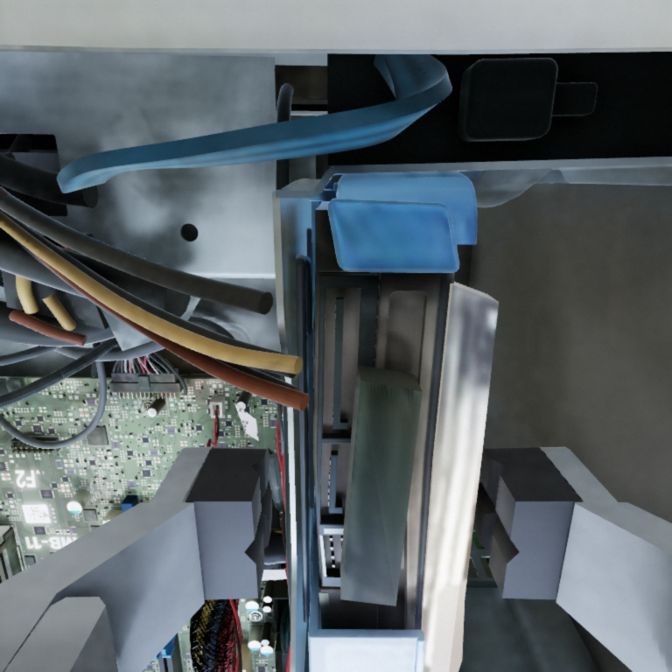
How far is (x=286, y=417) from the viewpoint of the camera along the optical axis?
100mm

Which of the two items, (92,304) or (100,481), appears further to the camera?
(100,481)

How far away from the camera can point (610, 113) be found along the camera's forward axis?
0.08m

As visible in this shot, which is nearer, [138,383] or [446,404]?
[446,404]

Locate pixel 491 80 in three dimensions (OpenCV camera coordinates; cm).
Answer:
(2.4, -4.0, 7.2)

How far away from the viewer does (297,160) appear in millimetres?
194

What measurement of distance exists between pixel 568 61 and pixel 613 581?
82 millimetres

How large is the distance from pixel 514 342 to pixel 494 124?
10.0 cm

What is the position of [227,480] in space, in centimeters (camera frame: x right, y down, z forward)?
(-1.6, 2.2, 6.9)

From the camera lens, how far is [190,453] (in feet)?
0.25

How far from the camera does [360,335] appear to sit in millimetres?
65

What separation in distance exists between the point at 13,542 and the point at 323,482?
24.7 cm

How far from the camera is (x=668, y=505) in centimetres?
8.6

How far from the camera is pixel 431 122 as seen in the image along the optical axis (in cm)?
8.2

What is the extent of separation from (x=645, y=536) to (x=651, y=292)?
0.05m

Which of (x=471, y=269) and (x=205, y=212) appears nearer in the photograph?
(x=205, y=212)

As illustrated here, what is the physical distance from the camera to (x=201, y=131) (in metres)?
0.11
